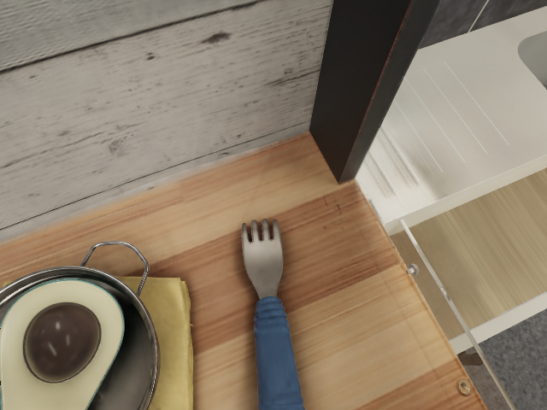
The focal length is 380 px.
Which one is more distant from the lens: the spot at x=387, y=347 or the light wood-grain panel seen at x=525, y=313?
I think the light wood-grain panel seen at x=525, y=313.
Give me the range from the camera to the spot at x=191, y=308. Measure in centimetres.
About 22.6 cm.
What is the true 3D distance from the light wood-grain panel seen at x=525, y=313 to the spot at x=191, y=308 in centimetres?
roughly 30.5 cm
Would you say the spot at x=522, y=333 lies more than 50 cm from where the camera is? Return a boolean.
True
Estimate the camera's range to the spot at x=279, y=393. Measure in centimetres.
Depth: 19.5 cm.
